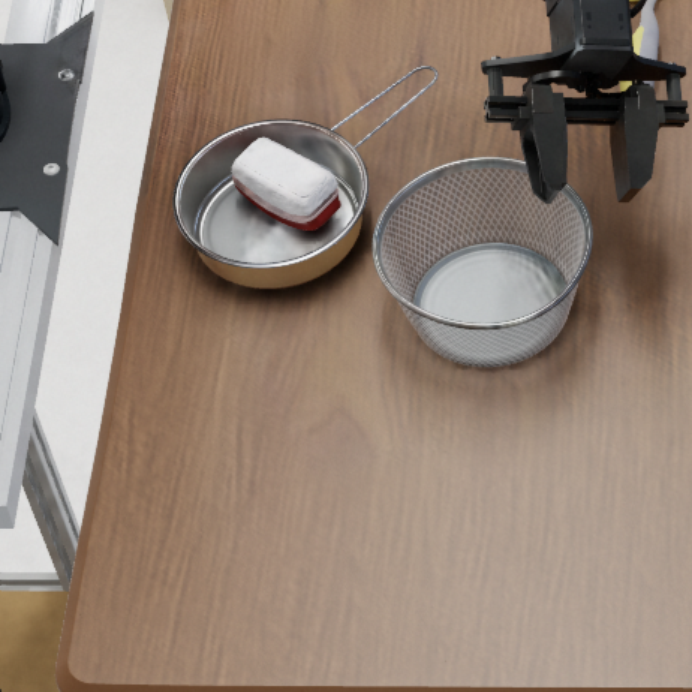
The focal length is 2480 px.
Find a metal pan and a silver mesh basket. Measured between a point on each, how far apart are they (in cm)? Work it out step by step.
Metal pan: pixel (264, 243), depth ≈ 132.7 cm
Silver mesh basket: pixel (484, 243), depth ≈ 131.2 cm
Gap in the image plane ≈ 11.8 cm
Depth gap = 132.7 − 131.2 = 1.5 cm
Straight-line distance = √(gap in the image plane² + depth gap²) = √(11.8² + 1.5²) = 11.9 cm
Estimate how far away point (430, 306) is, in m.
1.291
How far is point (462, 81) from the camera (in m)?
1.391
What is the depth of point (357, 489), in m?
1.226
